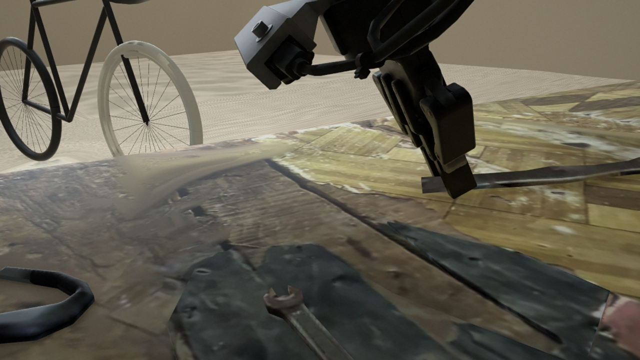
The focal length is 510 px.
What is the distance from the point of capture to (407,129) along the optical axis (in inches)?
16.15

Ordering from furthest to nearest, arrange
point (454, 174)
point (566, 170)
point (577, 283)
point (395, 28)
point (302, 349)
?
point (566, 170), point (454, 174), point (395, 28), point (577, 283), point (302, 349)

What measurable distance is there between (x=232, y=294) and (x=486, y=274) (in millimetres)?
142

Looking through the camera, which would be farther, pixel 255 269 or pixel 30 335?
pixel 255 269

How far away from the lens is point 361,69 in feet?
0.699

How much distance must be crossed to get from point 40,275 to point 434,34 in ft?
0.824

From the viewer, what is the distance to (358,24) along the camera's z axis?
0.329m

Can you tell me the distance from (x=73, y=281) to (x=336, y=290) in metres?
0.146

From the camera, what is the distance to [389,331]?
0.791 ft

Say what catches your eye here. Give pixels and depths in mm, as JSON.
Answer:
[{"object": "black curved strip", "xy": [38, 324], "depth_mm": 247}, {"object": "long spanner", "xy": [543, 174], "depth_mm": 430}, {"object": "small dark spanner", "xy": [299, 312], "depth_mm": 249}]

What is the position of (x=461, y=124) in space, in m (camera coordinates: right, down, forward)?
(0.092, -0.036, 0.334)

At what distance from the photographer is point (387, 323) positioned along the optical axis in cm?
24.7

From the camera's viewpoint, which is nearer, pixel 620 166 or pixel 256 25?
pixel 256 25

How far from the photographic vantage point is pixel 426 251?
31.8 cm

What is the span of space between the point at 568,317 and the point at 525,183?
7.30 inches

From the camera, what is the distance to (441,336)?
23.7 centimetres

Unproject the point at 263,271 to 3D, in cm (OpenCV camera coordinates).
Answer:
(-3.3, 5.3, 29.9)

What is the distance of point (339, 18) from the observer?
0.335 metres
